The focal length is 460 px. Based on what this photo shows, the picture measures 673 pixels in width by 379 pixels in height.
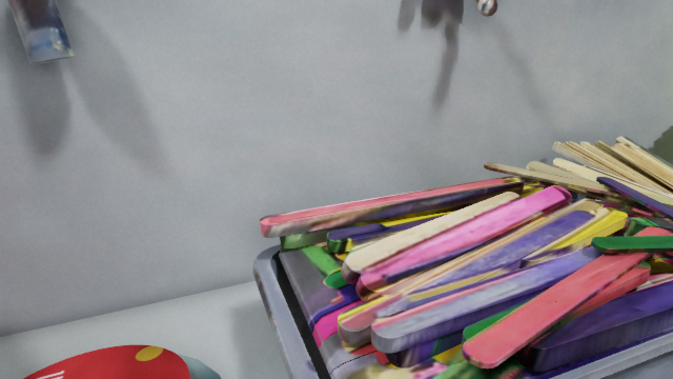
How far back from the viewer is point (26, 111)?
0.192 meters

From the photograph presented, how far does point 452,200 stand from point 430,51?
0.084 meters

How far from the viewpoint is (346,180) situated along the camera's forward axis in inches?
9.85

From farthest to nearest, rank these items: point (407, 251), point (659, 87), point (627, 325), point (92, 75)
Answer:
point (659, 87), point (92, 75), point (407, 251), point (627, 325)

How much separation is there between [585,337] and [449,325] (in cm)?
3.9

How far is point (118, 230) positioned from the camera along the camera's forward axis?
0.723 feet

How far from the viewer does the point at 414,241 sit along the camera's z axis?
17.3 centimetres

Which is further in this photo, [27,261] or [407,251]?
[27,261]

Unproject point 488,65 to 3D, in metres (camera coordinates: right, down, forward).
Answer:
(0.084, -0.068, 0.254)

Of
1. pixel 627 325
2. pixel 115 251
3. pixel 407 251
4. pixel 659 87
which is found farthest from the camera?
pixel 659 87

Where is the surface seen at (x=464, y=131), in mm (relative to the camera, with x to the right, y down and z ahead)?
(73, -33, 263)

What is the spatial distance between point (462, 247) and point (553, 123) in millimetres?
151

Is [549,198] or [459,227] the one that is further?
[549,198]

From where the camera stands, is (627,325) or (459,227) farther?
(459,227)

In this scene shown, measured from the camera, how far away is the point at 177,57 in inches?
8.00

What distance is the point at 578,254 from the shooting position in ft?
0.549

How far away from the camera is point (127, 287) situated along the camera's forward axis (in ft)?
0.759

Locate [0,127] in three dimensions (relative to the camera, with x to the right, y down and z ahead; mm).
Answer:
(-140, -26, 191)

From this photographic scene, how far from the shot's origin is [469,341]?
0.399 ft

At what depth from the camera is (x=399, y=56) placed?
0.773 feet

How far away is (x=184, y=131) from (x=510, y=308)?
0.519ft

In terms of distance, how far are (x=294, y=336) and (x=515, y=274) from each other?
77 millimetres

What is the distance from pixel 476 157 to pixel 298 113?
11.3cm
